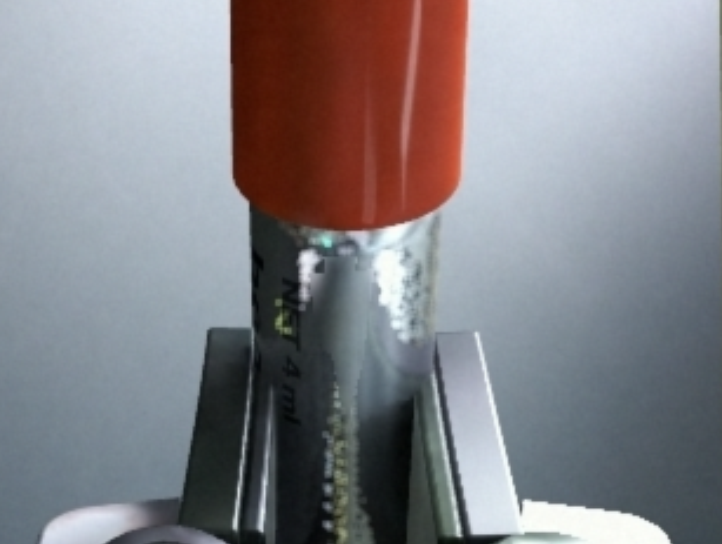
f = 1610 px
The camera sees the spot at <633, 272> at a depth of 48.4cm.
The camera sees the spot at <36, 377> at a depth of 35.1cm.
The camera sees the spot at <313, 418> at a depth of 14.2cm.
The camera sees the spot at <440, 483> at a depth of 12.9cm.
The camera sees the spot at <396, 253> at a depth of 13.3cm.
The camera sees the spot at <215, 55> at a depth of 41.0cm.
